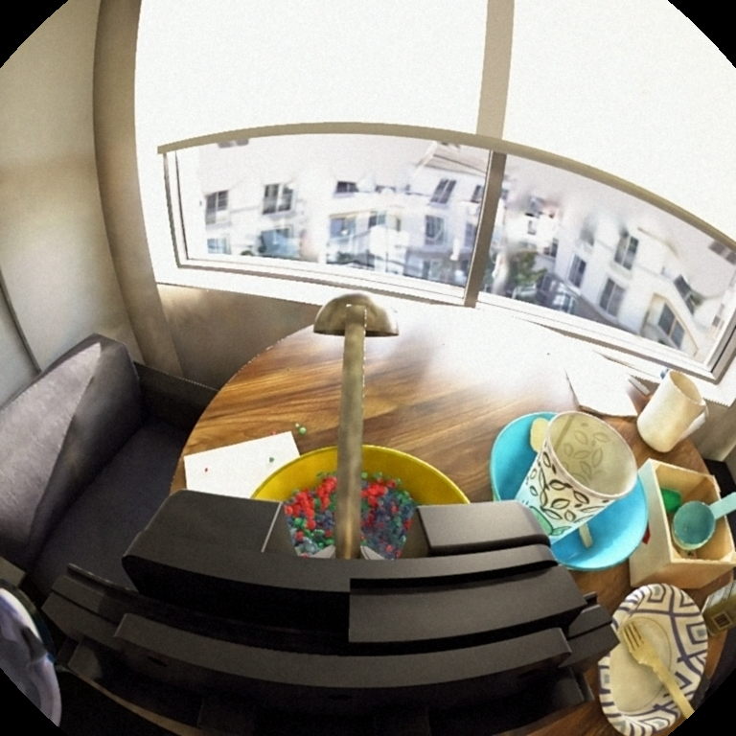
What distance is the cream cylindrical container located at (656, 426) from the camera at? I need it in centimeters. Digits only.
33.8

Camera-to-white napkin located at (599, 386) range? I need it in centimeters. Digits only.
45.8

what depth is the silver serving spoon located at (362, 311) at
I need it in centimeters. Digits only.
20.8

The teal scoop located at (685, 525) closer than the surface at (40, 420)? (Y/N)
Y

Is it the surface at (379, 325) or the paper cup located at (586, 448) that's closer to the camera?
surface at (379, 325)

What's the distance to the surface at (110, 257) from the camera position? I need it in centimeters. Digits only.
116.3

